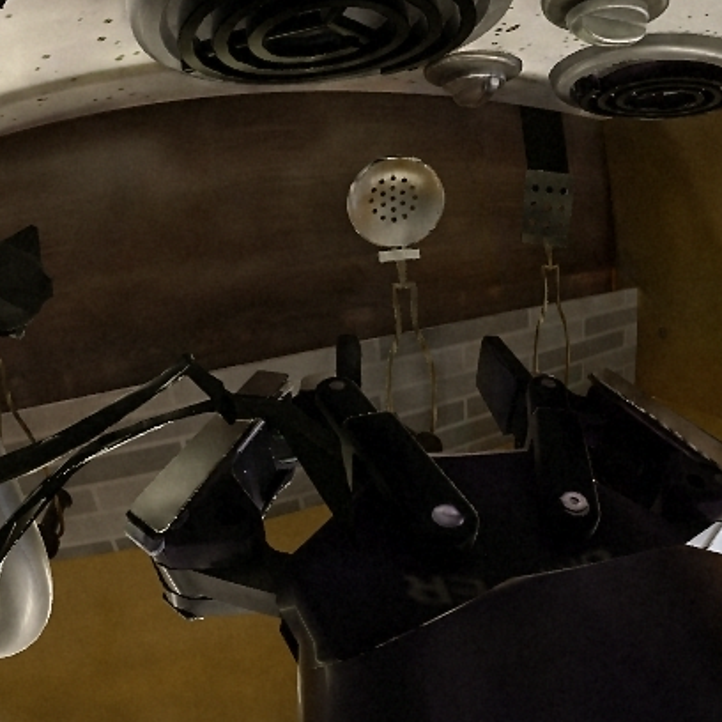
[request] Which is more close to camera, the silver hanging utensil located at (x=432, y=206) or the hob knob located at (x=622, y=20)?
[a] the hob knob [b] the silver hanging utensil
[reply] a
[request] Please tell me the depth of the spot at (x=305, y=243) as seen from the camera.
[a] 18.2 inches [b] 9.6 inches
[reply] b
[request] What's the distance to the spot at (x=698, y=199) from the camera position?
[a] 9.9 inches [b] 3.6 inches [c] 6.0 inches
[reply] a
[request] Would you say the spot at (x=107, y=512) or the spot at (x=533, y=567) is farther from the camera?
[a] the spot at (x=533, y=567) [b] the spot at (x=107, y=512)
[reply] b
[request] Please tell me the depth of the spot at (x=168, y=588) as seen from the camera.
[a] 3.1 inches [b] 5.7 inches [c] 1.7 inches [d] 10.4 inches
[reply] a
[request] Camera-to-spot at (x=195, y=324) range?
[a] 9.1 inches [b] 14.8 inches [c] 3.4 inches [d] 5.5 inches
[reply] a
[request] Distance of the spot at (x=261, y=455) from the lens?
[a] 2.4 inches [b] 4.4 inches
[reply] b
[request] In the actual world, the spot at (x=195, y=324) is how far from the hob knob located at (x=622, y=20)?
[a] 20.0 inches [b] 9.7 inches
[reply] b
